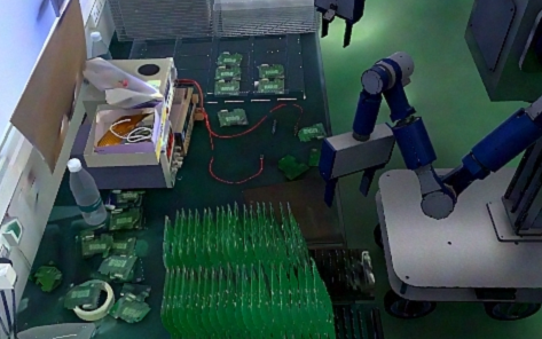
Query: Is the distance from the camera to the dark tray at (189, 61) smaller than the distance from the camera to the spot at (78, 41)?
Result: No.
Query: Which sits further from the lens, the brown cardboard sheet at (40, 107) or the spot at (140, 180)?
Result: The spot at (140, 180).
Query: Need depth of the spot at (132, 141) from the camera.
Result: 1.31m.
Query: The dark tray at (189, 61) is how far from the spot at (488, 80)?
Result: 0.99m.
Query: Tell me the distance between the camera and the spot at (39, 135).
Result: 1.18m.
